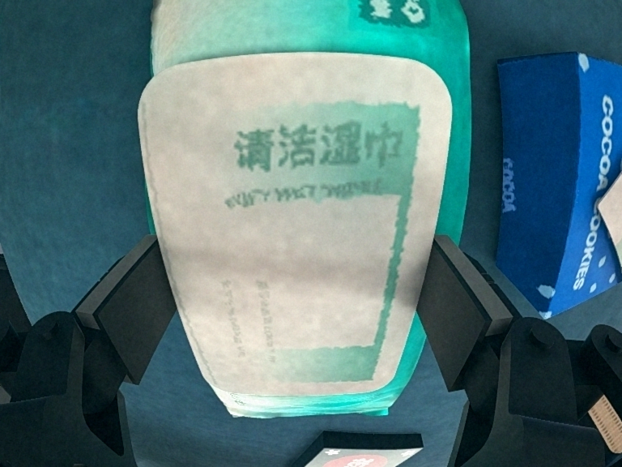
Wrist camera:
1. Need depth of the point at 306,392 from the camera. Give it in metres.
0.094 metres.
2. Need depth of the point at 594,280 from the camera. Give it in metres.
0.078 metres.
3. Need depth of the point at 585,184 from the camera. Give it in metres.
0.060 metres.
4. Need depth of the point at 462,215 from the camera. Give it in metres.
0.080 metres.
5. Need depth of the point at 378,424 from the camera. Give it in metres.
0.193 metres.
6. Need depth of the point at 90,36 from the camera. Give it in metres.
0.076 metres.
